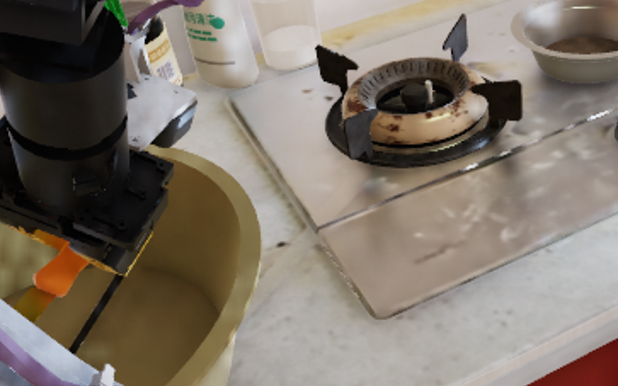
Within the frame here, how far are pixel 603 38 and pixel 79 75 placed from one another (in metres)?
0.651

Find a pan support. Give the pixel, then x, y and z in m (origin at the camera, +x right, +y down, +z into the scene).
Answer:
(336, 72), at (0.030, -0.130, 0.797)

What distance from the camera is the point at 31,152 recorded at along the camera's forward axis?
0.382 m

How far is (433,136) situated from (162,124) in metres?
0.310

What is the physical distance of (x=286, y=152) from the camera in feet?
2.461

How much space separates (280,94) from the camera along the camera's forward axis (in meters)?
0.849

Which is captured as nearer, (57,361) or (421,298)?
(57,361)

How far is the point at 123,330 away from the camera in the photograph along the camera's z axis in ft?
1.955

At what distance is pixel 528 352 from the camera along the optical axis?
50.4cm

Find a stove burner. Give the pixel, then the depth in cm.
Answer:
(409,126), 69.2 cm

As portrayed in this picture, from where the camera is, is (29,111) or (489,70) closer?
(29,111)

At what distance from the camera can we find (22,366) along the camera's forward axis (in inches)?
9.11

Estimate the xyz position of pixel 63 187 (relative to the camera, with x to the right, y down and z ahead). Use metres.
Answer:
(-0.126, -0.003, 0.402)

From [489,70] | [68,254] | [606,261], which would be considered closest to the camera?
[68,254]

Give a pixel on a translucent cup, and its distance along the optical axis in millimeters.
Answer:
(280,17), 866 millimeters

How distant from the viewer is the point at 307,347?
1.800 feet

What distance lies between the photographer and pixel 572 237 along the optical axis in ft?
1.917

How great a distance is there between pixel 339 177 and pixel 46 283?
0.303m

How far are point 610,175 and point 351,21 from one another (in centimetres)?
47.2

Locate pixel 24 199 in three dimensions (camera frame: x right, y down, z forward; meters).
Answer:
(-0.154, 0.004, 0.425)
